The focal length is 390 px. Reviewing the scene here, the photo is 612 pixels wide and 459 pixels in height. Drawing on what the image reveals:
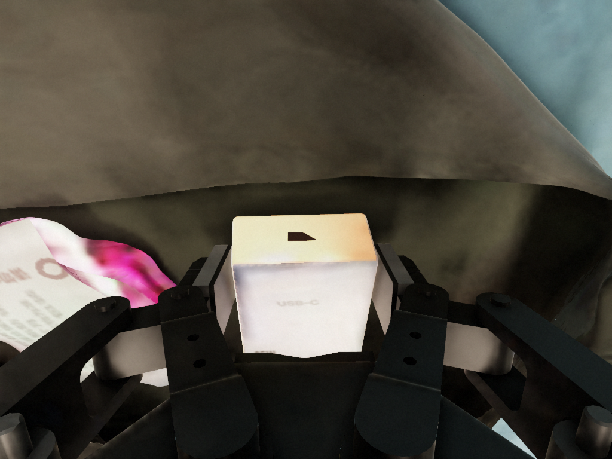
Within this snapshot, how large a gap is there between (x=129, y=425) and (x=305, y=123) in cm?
30.8

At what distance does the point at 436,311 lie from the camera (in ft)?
0.33

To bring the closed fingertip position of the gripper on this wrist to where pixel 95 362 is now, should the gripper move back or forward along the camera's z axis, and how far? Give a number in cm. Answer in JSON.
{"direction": "back", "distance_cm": 5.0}

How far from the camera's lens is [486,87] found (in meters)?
0.11

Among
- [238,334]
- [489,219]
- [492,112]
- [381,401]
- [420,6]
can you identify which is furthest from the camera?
[238,334]

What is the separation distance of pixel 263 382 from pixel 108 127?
0.336ft

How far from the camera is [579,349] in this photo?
8.5 cm

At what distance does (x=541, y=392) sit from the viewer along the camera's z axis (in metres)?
0.08

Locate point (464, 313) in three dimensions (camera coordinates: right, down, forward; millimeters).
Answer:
(45, 24, 109)

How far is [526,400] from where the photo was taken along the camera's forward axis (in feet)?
0.29

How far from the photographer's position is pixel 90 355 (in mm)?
90

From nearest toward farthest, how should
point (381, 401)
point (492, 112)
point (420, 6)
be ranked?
point (381, 401) → point (420, 6) → point (492, 112)

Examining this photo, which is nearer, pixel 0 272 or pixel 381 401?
pixel 381 401

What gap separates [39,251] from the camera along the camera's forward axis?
139mm

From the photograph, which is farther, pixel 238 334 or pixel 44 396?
pixel 238 334

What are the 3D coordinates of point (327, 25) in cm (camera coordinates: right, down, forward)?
(0.6, -5.4, 10.2)

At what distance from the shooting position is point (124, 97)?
0.12 m

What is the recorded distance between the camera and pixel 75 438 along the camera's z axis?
0.09 meters

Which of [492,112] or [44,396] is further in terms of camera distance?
[492,112]

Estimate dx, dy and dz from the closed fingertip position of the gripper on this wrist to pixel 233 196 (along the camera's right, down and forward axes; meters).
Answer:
(-0.028, -0.029, 0.004)

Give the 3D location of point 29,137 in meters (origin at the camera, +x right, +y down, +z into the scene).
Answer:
(-0.095, -0.032, 0.133)

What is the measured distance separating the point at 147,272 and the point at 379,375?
13.7 centimetres

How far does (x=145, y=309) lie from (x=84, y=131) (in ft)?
0.22

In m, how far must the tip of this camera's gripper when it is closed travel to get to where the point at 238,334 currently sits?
0.09

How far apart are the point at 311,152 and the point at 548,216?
0.340ft

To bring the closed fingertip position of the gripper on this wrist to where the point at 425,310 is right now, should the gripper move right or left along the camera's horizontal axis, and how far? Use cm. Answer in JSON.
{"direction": "right", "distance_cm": 3.2}

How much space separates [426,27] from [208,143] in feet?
0.26
